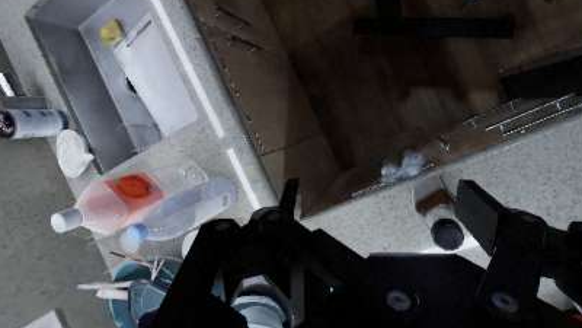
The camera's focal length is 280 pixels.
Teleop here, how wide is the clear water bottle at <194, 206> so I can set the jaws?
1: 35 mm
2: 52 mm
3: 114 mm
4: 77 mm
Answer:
4
